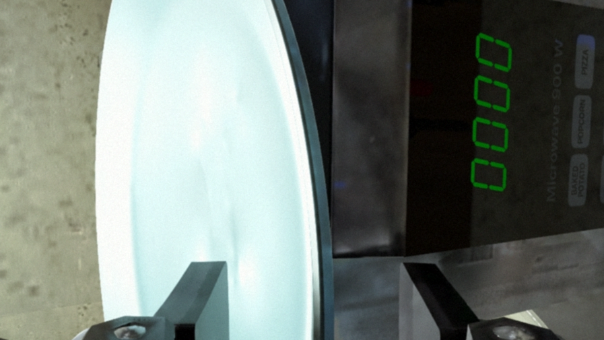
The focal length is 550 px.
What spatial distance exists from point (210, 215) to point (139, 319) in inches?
4.84

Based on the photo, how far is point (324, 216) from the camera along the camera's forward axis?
10.4cm

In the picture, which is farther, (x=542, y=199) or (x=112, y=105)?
(x=112, y=105)

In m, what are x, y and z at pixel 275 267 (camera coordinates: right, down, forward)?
(-0.007, 0.027, 0.152)

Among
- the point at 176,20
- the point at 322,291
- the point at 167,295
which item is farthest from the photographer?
the point at 167,295

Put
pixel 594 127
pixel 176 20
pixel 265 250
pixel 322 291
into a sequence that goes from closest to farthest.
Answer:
pixel 322 291, pixel 265 250, pixel 594 127, pixel 176 20

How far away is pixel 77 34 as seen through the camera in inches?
17.52

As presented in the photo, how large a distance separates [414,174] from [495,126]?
0.105ft

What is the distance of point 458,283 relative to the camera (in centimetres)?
20.6

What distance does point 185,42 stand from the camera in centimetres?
21.1

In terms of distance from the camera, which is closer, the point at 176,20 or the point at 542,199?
the point at 542,199

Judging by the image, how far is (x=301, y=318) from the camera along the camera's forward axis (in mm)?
138

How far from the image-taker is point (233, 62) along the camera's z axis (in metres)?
0.17

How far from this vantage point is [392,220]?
5.57 inches

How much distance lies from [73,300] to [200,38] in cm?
33.9

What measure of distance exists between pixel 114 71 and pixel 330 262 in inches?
8.10

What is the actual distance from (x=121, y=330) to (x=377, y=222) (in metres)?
0.08

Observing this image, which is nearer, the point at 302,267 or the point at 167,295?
the point at 302,267

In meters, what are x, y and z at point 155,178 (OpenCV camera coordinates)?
(-0.068, 0.004, 0.257)

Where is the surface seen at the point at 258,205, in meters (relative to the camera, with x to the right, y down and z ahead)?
(-0.013, 0.010, 0.161)

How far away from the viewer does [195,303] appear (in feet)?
0.29

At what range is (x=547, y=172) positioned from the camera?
16.9cm

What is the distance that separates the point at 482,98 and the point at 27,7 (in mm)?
395
